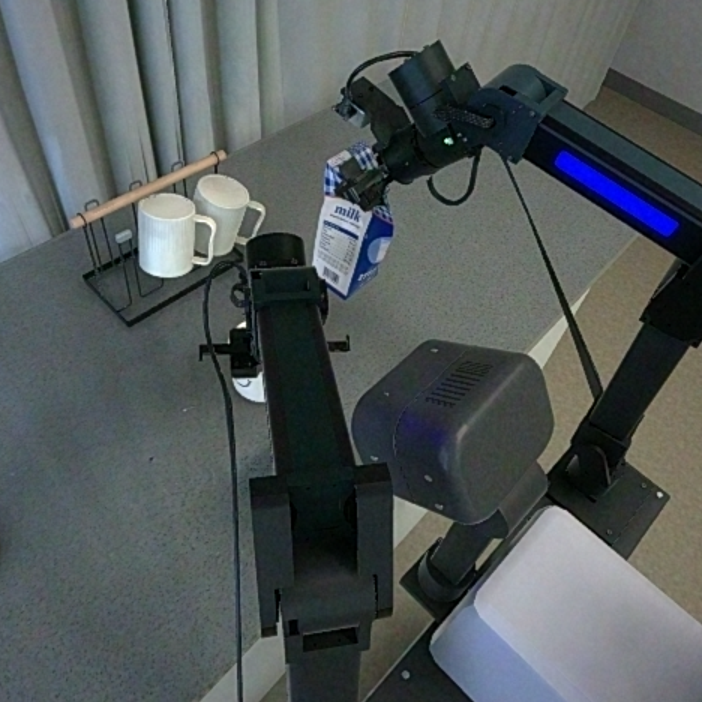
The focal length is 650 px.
Which lies at the greater depth: the black metal cup rack at 206,162 or the surface at 437,482?
Answer: the black metal cup rack at 206,162
Compared to the surface at 461,528, how much farther from the lens is the surface at 378,51?
Answer: 2.9 ft
Work out how far the surface at 701,459 is from the camera's viewpoint.
Answer: 6.5 ft
From the camera, how far is the surface at 84,539?
Answer: 2.6 ft
